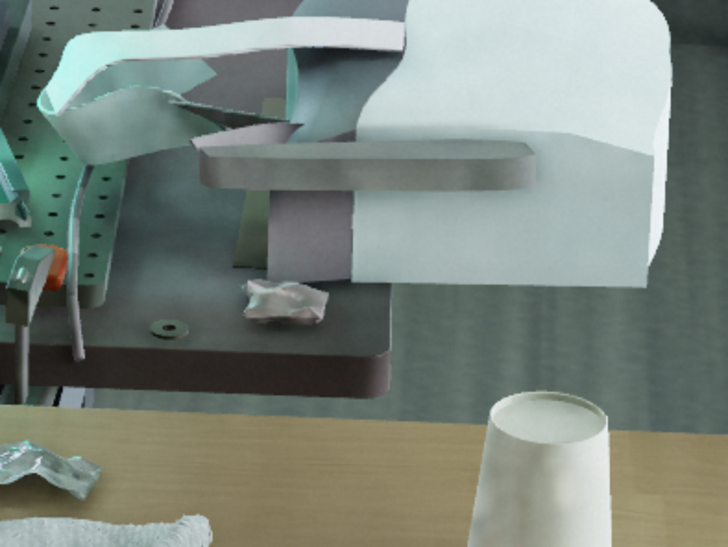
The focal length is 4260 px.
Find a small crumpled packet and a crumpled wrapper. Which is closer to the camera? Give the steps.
Small crumpled packet: at (261, 292), depth ≈ 222.4 cm
Crumpled wrapper: at (76, 470), depth ≈ 198.1 cm
Compare the depths: 198.1 < 222.4
Closer to the camera: crumpled wrapper
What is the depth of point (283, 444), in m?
2.021
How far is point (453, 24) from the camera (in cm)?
233.1
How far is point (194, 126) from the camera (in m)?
2.318
